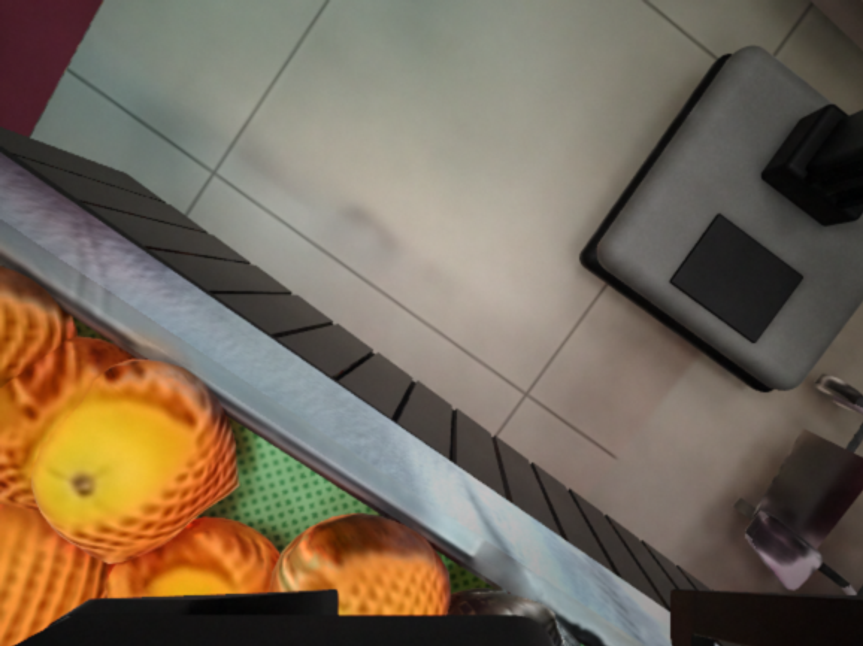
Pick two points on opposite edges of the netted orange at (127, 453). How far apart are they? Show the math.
True size ≈ 7.6 cm
Opposite edges: (84, 398), (184, 527)
Apparent size = √((184 − 84)² + (527 − 398)²) = 163 px
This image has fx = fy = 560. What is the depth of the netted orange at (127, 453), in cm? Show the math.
Depth = focal length × true size ÷ apparent size = 560 × 7.6 ÷ 163 = 26.1 cm
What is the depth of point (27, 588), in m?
0.257
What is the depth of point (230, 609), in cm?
9.1
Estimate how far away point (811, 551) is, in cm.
105.9
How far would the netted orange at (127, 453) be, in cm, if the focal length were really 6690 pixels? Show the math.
Depth = focal length × true size ÷ apparent size = 6690 × 7.6 ÷ 163 = 311.9 cm
